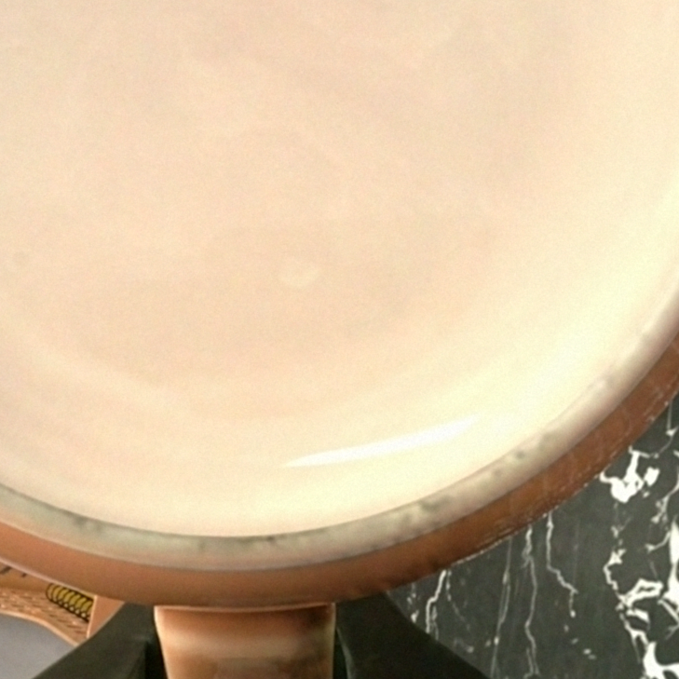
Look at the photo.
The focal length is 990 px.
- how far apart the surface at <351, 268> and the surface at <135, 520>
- 1 inch
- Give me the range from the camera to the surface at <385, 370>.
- 3 inches
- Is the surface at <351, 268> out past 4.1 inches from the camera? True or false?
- False
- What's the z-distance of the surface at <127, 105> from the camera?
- 3 inches
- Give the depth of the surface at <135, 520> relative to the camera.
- 3 inches
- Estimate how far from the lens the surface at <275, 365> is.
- 3 inches
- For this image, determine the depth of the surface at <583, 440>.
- 3 inches
